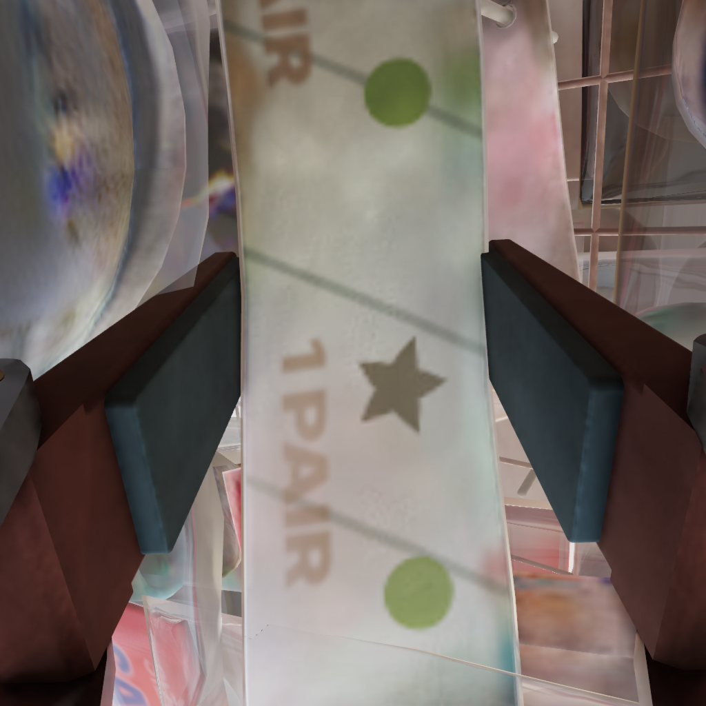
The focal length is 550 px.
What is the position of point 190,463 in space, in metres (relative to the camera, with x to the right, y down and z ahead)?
(-0.020, 0.014, 0.067)

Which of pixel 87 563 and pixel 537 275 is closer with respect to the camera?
pixel 87 563

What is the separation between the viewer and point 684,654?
0.150 feet

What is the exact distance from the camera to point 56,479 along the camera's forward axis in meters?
0.044

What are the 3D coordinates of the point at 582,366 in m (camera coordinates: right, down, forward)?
(0.022, 0.001, 0.054)

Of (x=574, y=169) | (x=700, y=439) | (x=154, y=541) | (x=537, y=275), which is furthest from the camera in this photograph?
(x=574, y=169)

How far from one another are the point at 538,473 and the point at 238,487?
0.383ft

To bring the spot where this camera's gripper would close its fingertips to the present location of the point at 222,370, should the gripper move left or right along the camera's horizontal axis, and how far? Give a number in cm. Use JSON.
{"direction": "left", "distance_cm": 2.2}

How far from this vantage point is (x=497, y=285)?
8.7cm

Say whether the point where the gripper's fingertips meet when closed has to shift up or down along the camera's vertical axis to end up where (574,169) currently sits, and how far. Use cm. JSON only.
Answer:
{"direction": "up", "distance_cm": 6.7}

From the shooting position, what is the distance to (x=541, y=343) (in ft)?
0.214

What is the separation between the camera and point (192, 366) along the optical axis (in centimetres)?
7.0

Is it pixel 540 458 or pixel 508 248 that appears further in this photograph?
pixel 508 248

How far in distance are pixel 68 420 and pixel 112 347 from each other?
0.017m

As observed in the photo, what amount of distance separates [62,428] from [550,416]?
5.0cm

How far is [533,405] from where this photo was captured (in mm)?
70

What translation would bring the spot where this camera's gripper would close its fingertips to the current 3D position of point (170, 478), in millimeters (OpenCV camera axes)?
(-22, 25, -50)

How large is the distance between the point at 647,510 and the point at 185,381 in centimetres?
5.0

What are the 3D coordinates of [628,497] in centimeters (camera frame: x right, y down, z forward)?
(2.5, 1.3, 5.1)

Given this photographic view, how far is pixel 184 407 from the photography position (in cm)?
6.6

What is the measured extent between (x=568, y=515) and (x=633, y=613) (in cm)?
1.1

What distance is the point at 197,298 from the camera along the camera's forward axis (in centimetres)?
8.1

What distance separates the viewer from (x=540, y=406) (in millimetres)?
67

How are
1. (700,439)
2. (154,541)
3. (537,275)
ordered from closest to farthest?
(700,439) < (154,541) < (537,275)

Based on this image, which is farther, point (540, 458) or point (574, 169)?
point (574, 169)

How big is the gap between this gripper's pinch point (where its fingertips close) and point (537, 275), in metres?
0.039
